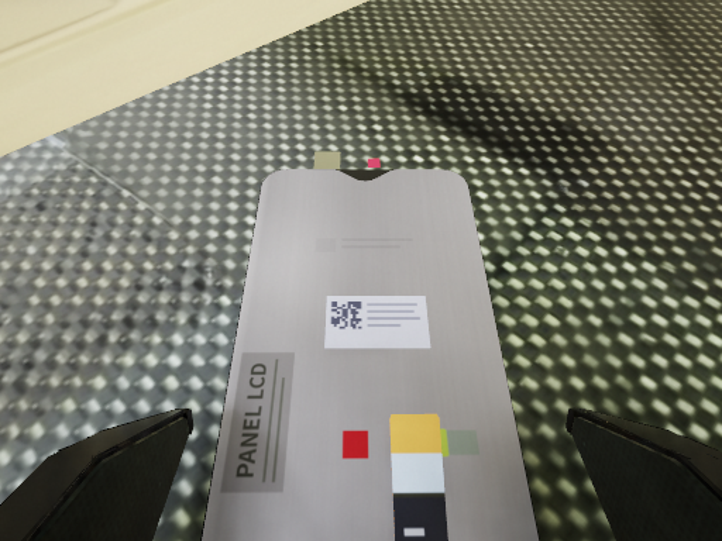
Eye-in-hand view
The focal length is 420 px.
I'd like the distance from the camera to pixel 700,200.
Around 5.7 inches
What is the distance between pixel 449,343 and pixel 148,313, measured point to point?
Around 3.3 inches
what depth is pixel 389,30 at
Around 8.0 inches
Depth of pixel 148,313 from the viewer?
Around 4.7 inches
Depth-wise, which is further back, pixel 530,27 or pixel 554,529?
Pixel 530,27
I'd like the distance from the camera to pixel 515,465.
Around 3.8 inches
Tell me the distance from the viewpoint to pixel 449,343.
Around 4.4 inches
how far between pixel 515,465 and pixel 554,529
Around 0.6 inches
